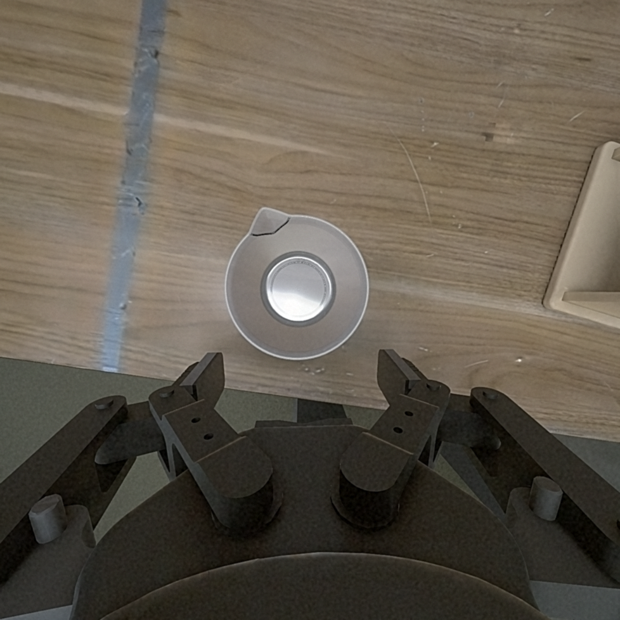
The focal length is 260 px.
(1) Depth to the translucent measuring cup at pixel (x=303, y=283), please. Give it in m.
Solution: 0.230 m
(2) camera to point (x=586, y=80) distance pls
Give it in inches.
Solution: 9.0 in
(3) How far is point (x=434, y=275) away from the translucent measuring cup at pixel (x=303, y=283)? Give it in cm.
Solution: 11.8 cm
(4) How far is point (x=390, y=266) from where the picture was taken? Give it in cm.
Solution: 23.3 cm
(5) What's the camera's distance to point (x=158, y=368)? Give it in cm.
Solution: 23.2 cm
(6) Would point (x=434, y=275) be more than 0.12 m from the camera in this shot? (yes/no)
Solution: yes
